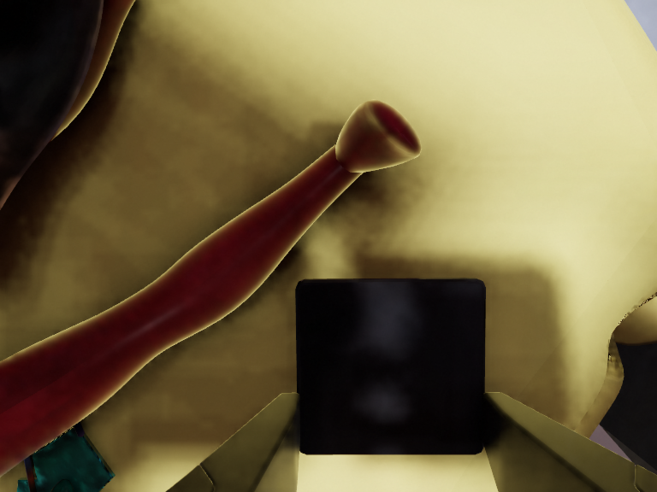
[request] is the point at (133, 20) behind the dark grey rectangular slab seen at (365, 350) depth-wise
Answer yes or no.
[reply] yes
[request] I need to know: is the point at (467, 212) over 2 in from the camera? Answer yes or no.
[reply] yes
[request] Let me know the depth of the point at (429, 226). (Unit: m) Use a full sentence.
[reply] The point at (429, 226) appears at a camera distance of 0.141 m.
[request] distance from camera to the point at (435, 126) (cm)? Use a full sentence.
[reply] Measured from the camera, the point at (435, 126) is 13.9 cm away.
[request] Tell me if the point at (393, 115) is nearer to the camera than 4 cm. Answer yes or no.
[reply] no
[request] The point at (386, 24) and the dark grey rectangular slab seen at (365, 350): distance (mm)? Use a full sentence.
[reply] The distance from the point at (386, 24) to the dark grey rectangular slab seen at (365, 350) is 95 mm.
